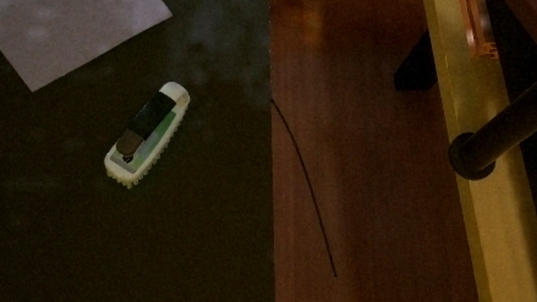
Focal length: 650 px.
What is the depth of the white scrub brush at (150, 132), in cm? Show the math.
Real size ~ 10.5 cm
Endpoints: (116, 179), (183, 88)
Size in the image = sqrt((183 - 116)**2 + (179 - 88)**2) = 113 px
Distance = focal length * real size / size in the image = 650 * 10.5 / 113 = 60.4 cm
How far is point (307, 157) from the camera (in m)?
1.485
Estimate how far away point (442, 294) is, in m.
1.417
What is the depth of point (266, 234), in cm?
64.5
